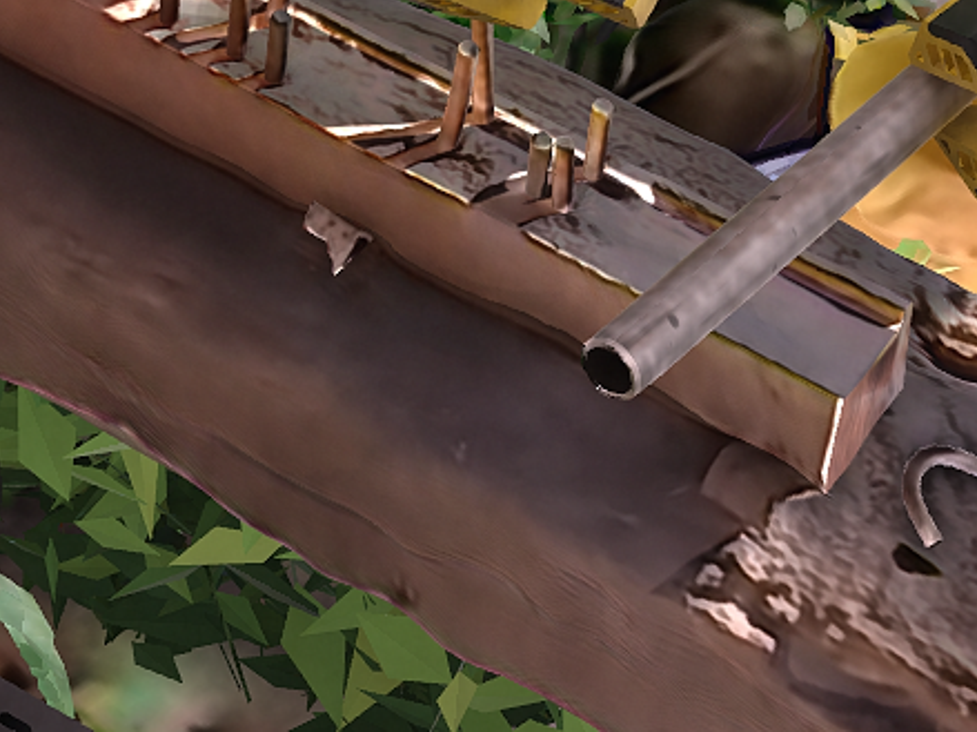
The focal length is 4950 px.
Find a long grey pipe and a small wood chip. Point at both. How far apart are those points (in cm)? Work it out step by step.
Long grey pipe: pixel (670, 337), depth ≈ 182.2 cm
Small wood chip: pixel (343, 230), depth ≈ 203.8 cm
Offset in the image plane ≈ 11.6 cm
Depth offset = 203.8 - 182.2 = 21.6 cm
Straight-line distance = √(offset in the image plane² + depth offset²) = √(11.6² + 21.6²) = 24.5 cm
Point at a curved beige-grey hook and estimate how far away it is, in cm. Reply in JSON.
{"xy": [926, 526], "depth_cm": 194.0}
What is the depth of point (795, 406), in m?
1.94
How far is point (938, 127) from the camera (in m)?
1.93
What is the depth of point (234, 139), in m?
2.07
